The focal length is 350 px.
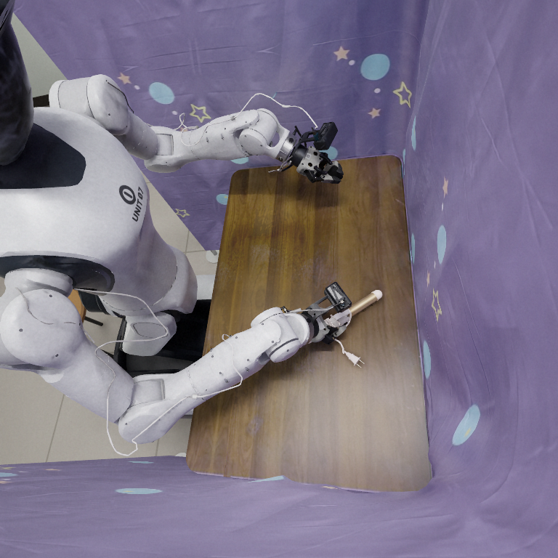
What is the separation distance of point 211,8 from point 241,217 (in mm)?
573

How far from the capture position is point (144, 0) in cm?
82.0

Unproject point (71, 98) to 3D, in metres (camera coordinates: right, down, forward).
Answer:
(-0.414, -0.360, 0.697)

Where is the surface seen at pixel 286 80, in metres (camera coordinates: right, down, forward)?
(0.020, -0.531, 0.934)

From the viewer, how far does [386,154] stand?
1.188 metres

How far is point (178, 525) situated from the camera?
37.1cm

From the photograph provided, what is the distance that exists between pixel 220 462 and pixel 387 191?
929mm

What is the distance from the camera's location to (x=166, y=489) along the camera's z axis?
633 mm

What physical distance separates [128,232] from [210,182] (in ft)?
2.693

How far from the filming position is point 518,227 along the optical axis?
1.162 feet

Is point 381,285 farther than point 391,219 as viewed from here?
No

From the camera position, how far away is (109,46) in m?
0.926

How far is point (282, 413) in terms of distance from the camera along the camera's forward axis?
0.906 m

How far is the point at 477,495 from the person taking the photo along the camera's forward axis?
349mm

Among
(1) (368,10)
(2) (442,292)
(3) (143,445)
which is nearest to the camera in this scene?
(2) (442,292)

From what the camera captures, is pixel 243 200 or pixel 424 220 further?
pixel 243 200

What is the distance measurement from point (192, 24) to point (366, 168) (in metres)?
0.653

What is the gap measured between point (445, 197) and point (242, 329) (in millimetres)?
640

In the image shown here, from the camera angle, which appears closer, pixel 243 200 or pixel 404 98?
pixel 404 98

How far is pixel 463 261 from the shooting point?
515 mm

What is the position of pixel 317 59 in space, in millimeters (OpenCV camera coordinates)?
(96, -549, 876)

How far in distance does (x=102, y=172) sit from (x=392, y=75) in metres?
0.776

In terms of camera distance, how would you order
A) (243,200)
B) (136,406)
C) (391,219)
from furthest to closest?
(243,200) > (391,219) > (136,406)
